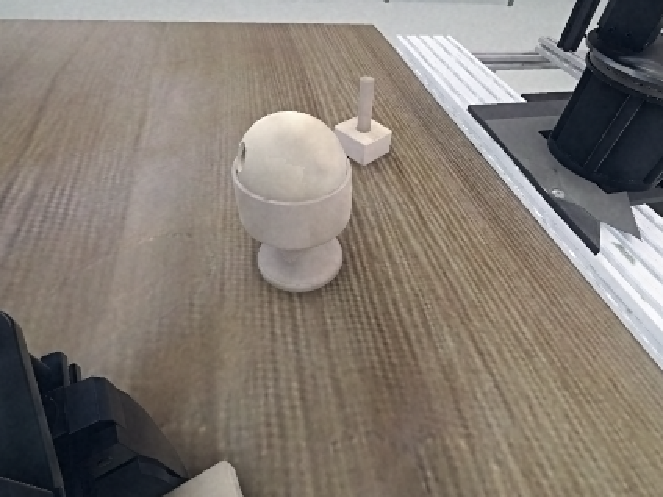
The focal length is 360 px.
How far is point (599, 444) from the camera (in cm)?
13.9
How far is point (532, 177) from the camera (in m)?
0.27
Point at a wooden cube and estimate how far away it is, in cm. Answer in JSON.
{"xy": [346, 132], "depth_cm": 23.9}
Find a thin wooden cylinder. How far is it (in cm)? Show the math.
Pixel: (366, 105)
Opposite edges: (363, 132), (367, 76)
Apparent size = √((367 − 363)² + (132 − 76)²) = 56 px
Actual size ≈ 3.5 cm
Depth = focal length × actual size ÷ apparent size = 360 × 3.5 ÷ 56 = 22.5 cm
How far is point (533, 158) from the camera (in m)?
0.28
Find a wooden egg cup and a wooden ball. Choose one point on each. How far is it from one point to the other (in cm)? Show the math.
Wooden egg cup: pixel (294, 233), depth ≈ 13.7 cm
Wooden ball: pixel (266, 157), depth ≈ 12.3 cm
Offset in the image plane ≈ 2.7 cm
Depth offset = 13.7 − 12.3 = 1.4 cm
Total distance = √(offset in the image plane² + depth offset²) = √(2.7² + 1.4²) = 3.0 cm
